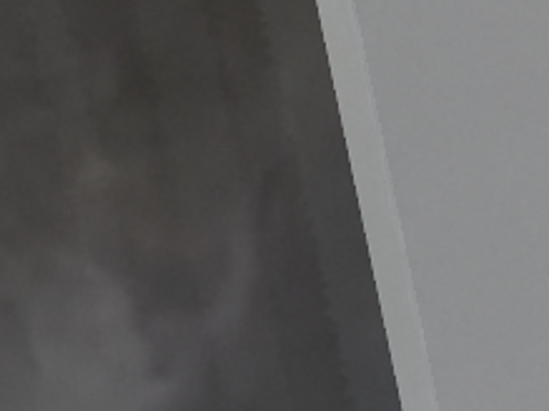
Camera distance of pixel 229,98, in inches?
43.6 in.

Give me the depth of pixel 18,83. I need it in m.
1.029 m.

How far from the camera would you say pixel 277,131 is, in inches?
44.4 in.

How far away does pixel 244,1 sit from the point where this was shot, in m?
1.109 m.

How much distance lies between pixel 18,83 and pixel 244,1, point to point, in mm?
183 mm.

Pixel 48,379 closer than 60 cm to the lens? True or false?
False.

